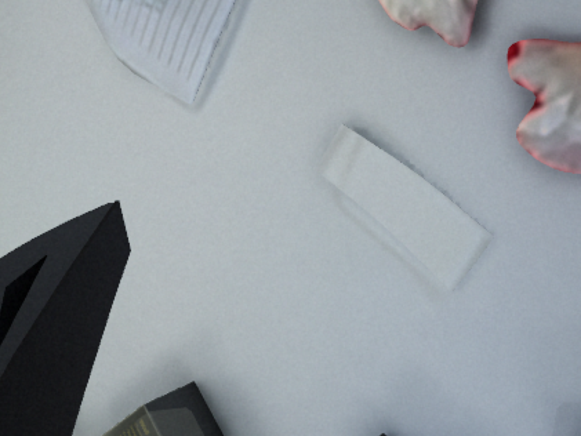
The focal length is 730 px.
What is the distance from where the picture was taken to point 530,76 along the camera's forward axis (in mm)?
232

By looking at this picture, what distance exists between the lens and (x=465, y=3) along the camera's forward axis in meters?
0.240

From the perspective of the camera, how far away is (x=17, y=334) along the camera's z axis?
0.300ft

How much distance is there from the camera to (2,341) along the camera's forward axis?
9.4cm

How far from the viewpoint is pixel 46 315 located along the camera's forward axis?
95 mm

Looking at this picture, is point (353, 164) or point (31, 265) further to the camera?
point (353, 164)

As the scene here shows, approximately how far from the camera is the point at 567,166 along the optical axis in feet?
0.755

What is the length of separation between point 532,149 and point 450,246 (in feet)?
0.156

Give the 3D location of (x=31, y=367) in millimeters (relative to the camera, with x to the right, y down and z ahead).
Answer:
(-32, 19, 92)

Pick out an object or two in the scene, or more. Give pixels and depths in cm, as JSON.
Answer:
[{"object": "white paper strip", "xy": [443, 229], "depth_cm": 26.4}]

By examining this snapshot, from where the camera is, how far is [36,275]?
0.105 meters

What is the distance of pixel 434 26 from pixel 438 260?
3.28 inches

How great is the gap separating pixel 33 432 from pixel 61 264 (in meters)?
0.023

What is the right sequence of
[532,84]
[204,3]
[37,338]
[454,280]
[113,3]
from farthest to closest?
[113,3]
[204,3]
[454,280]
[532,84]
[37,338]

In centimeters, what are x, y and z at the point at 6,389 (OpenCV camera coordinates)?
(-3.3, 2.0, 8.5)

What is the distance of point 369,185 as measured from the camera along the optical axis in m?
0.279

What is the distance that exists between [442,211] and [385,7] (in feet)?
0.249
